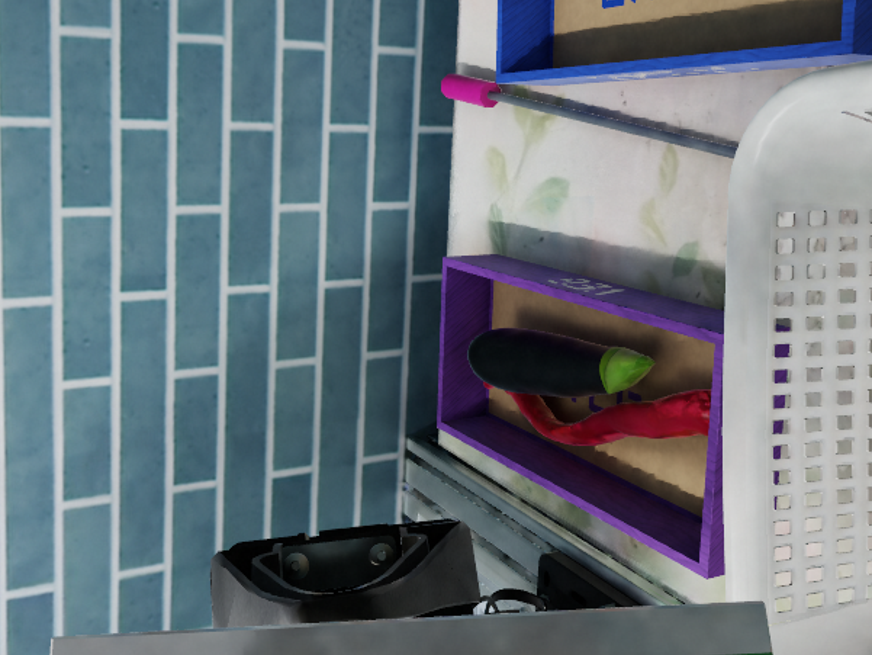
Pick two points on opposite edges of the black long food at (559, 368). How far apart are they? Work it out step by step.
Physical size ≈ 3.8 cm
Endpoints: (555, 396), (564, 335)
Size in the image = √((564 − 555)² + (396 − 335)²) = 62 px
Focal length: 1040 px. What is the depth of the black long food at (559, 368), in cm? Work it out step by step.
Distance from the camera = focal length × physical size / size in the image = 1040 × 3.8 / 62 = 63.7 cm
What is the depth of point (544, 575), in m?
0.706
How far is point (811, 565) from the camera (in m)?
0.426
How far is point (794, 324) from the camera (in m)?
0.419
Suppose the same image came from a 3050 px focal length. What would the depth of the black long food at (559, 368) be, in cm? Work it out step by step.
Distance from the camera = focal length × physical size / size in the image = 3050 × 3.8 / 62 = 186.9 cm
